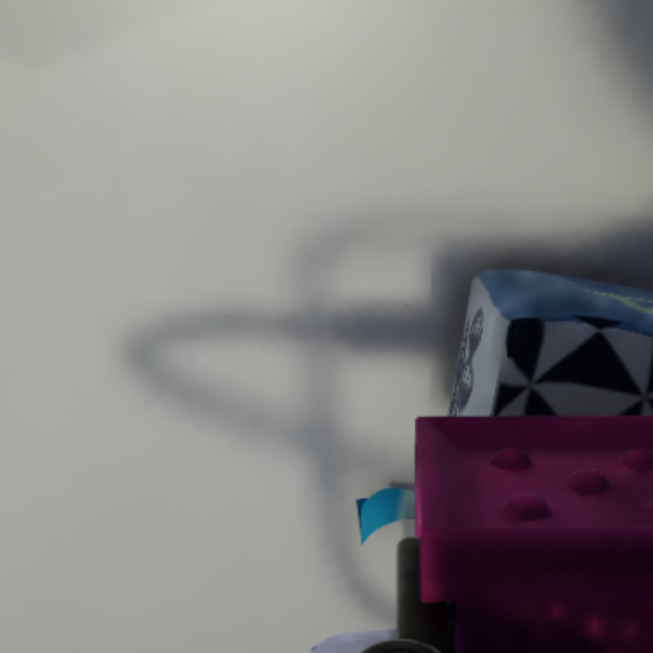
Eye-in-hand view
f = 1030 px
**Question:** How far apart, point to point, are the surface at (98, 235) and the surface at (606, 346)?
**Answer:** 15.7 centimetres

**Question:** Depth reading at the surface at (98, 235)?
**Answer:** 30.8 centimetres

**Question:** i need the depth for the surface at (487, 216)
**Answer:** 29.8 centimetres

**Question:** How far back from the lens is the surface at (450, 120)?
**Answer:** 29.3 centimetres

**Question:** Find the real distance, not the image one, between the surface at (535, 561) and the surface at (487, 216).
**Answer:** 17.4 centimetres

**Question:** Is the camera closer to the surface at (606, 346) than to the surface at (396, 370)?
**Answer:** yes

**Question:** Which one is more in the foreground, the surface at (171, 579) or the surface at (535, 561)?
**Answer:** the surface at (535, 561)

